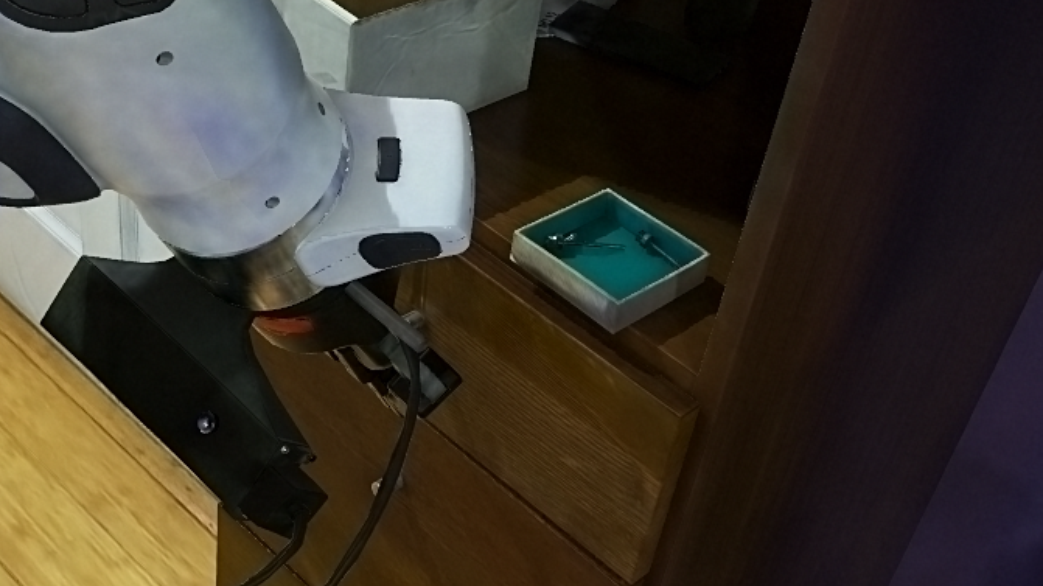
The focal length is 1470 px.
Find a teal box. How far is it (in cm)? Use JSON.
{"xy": [608, 216], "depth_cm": 77.6}
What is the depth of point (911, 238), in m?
0.757
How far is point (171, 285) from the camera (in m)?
0.617
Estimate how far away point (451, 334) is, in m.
0.790
